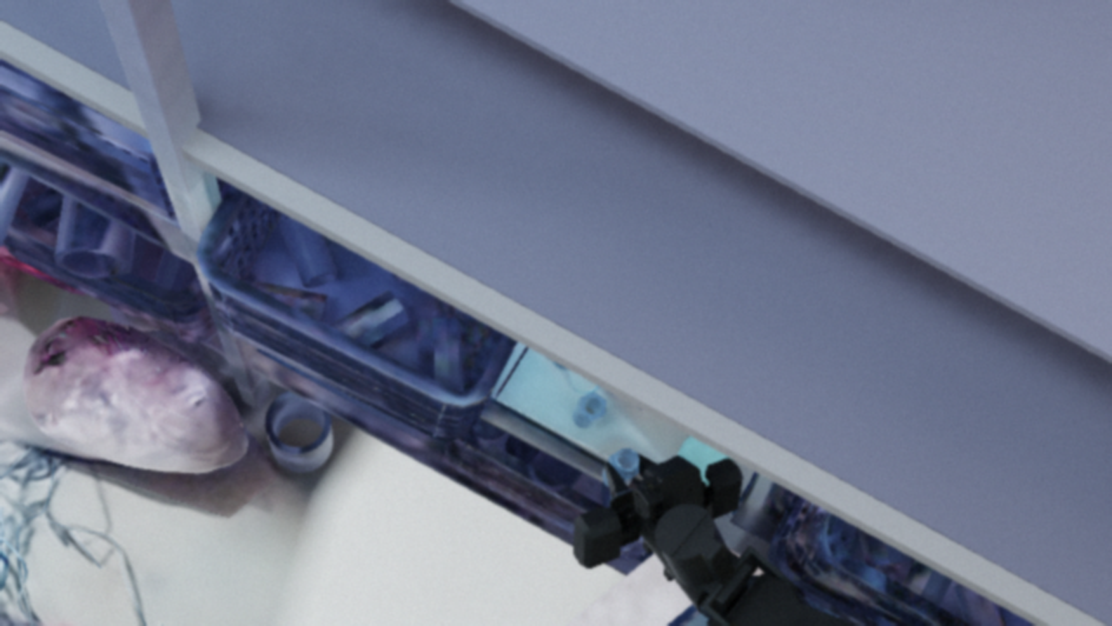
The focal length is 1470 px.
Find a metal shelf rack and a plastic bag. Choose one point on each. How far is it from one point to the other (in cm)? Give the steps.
Metal shelf rack: pixel (165, 73), depth ≈ 109.0 cm
Plastic bag: pixel (112, 364), depth ≈ 207.3 cm
Offset across the image ≈ 41.8 cm
Depth offset = 207.3 - 109.0 = 98.3 cm
Total distance = √(offset across the image² + depth offset²) = √(41.8² + 98.3²) = 106.8 cm
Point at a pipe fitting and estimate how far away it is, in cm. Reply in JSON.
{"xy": [315, 261], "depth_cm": 159.6}
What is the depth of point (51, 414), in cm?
208.1
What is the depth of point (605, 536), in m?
1.45
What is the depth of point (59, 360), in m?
2.08
